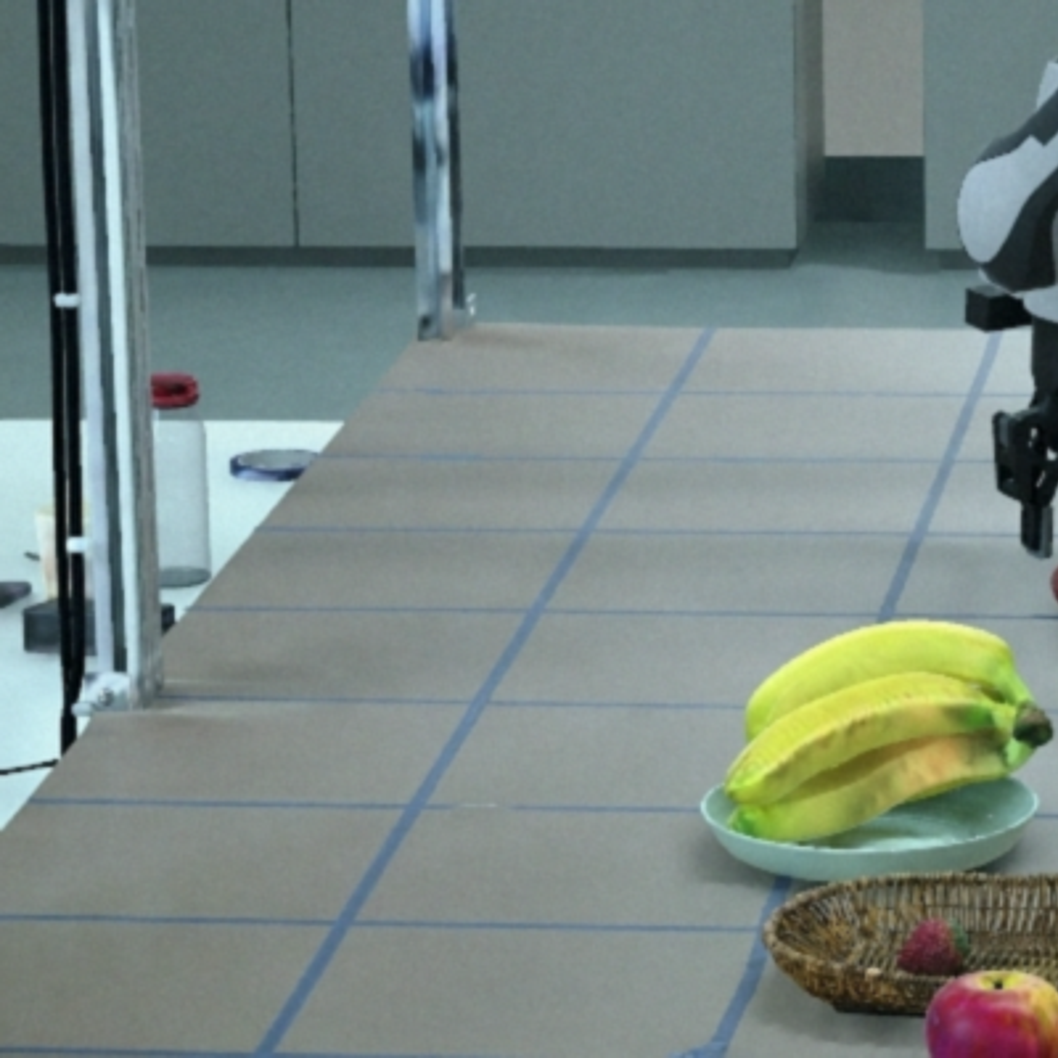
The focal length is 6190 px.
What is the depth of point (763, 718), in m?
3.61
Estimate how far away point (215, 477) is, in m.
5.00
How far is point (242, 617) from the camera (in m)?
4.21
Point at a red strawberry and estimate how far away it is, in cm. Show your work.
Pixel: (940, 953)
Edge pixels: (902, 946), (970, 946)
Span in the image = 970 - 902 = 68 px
Actual span ≈ 3.7 cm
Depth = focal length * actual span / span in the image = 6190 * 3.7 / 68 = 336.8 cm
